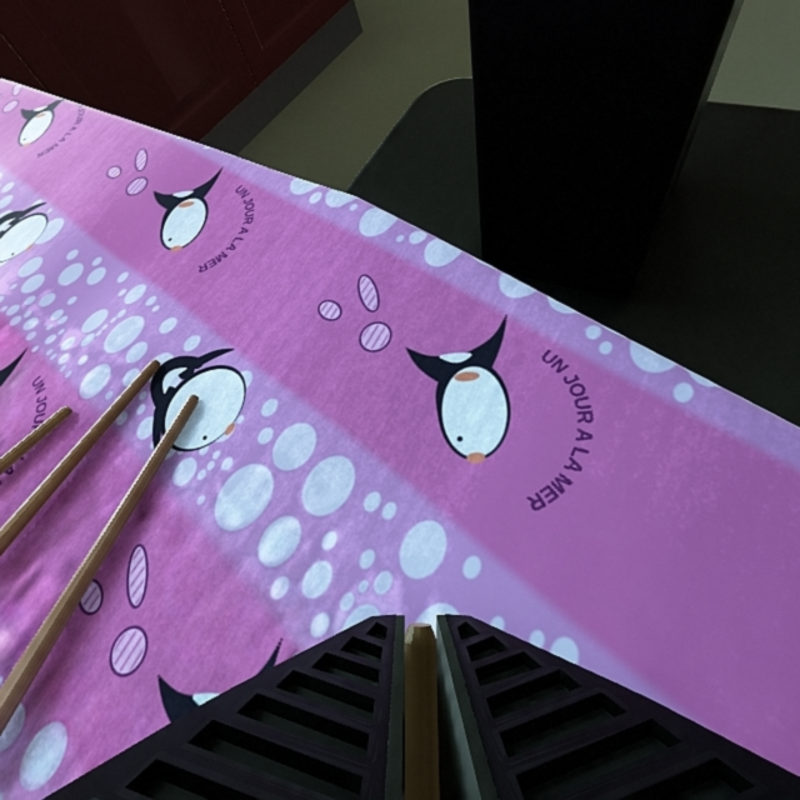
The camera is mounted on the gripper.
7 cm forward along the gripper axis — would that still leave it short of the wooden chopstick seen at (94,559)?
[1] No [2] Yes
2

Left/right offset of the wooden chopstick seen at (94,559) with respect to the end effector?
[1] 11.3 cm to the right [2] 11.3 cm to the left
2

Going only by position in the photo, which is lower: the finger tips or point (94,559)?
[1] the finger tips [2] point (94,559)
1

